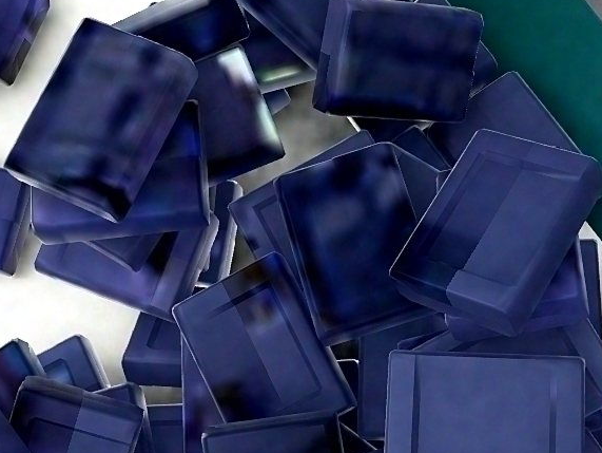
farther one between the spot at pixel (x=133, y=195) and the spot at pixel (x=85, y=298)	The spot at pixel (x=85, y=298).
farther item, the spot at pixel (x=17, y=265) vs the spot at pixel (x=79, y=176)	The spot at pixel (x=17, y=265).
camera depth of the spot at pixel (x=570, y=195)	0.309m.
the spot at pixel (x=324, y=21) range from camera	0.389m.
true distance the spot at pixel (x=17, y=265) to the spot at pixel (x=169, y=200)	0.109m.
